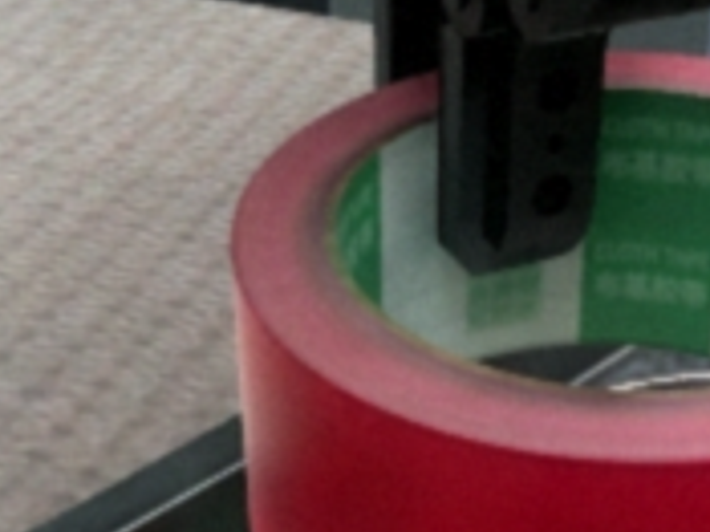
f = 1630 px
1. What's the range from the camera to pixel [196, 481]?
25.7 centimeters.
2. Find the distance between pixel [322, 383] and the camera.
17.6 centimeters.
3. How far from the camera would you say pixel [691, 517] is?
16.3 centimeters.
4. Who is nearer to the camera, pixel [192, 517] or pixel [253, 233]?
Pixel [253, 233].
5. I want the one farther from the camera, pixel [606, 172] or pixel [513, 444].
Pixel [606, 172].
6. Any idea how far pixel [322, 383] is from pixel [691, 517]?
4.1 centimeters.
